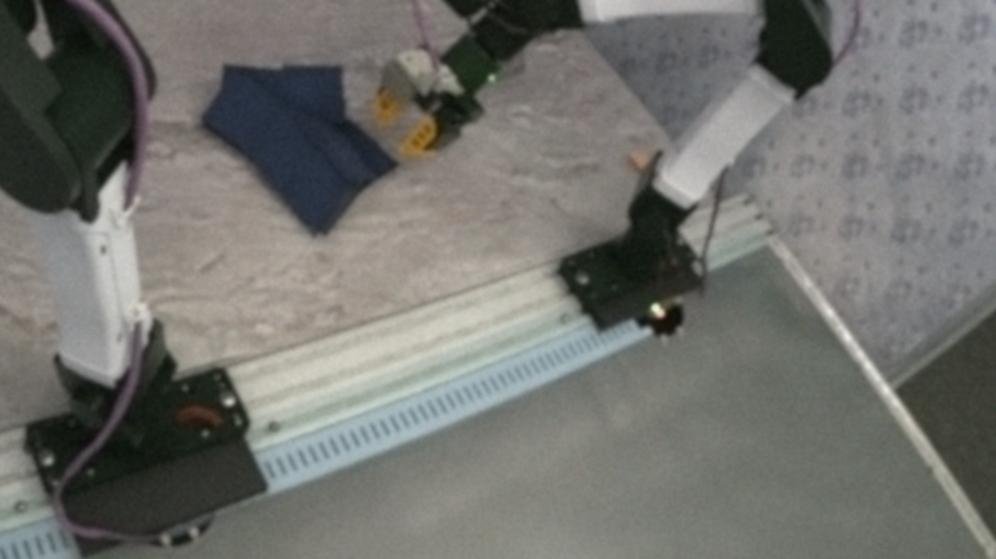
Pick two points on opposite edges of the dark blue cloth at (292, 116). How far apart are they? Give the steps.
Real size ≈ 20.7 cm
Edge pixels: (242, 66), (364, 189)
Apparent size = √((364 - 242)² + (189 - 66)²) = 173 px
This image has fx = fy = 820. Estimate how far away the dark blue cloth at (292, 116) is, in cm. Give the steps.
Depth = focal length × real size / apparent size = 820 × 20.7 / 173 = 98.1 cm
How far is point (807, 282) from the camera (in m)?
1.118
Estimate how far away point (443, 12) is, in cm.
124.4
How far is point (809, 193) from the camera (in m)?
1.099
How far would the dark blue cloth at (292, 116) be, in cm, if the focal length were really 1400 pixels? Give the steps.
Depth = focal length × real size / apparent size = 1400 × 20.7 / 173 = 167.5 cm
